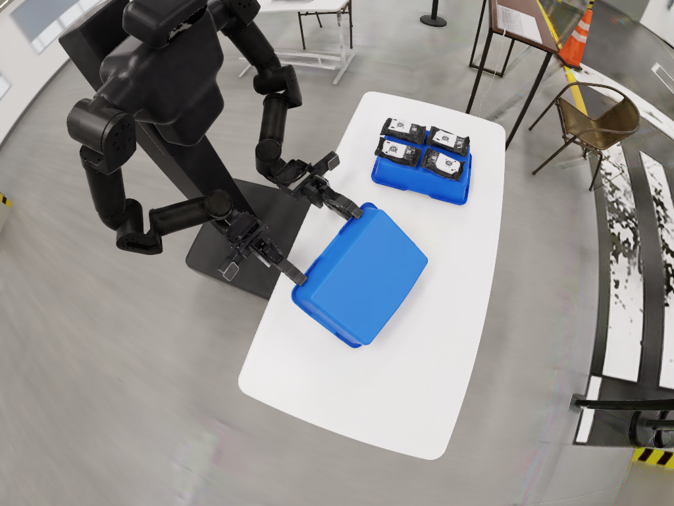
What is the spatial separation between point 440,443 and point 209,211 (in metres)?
0.849

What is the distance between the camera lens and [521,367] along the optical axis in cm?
131.9

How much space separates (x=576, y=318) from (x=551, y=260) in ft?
1.323

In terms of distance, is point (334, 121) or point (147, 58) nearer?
point (147, 58)

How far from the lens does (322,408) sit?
27.49 inches

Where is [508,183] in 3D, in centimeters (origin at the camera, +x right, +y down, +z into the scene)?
(115.6, -46.8, 173.6)

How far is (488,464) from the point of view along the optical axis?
114.6 cm

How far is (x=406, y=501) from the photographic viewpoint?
3.697 ft

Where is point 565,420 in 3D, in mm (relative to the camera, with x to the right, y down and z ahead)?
(1311, 959, 1157)

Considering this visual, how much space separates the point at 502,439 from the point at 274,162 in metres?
1.680

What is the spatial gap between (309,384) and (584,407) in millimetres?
1569

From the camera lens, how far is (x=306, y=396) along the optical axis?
0.713 meters

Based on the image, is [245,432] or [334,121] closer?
[245,432]

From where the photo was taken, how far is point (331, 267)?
25.56 inches

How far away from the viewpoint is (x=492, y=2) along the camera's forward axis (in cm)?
110.6

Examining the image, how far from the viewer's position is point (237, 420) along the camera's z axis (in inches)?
53.83

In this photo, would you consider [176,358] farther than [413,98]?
No
